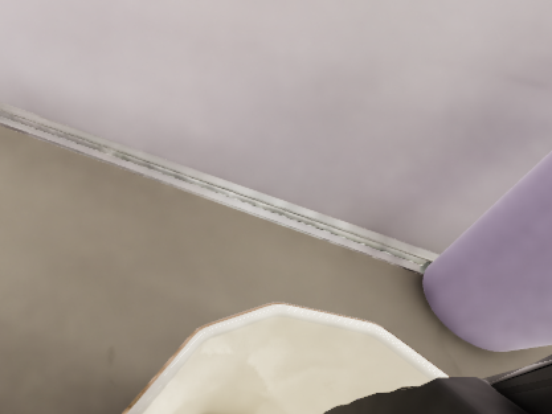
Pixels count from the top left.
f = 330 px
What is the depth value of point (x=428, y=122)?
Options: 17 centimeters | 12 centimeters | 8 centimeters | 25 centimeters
25 centimeters
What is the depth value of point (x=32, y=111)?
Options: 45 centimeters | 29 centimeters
29 centimeters
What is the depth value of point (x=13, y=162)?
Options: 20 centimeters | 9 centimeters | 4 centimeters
20 centimeters
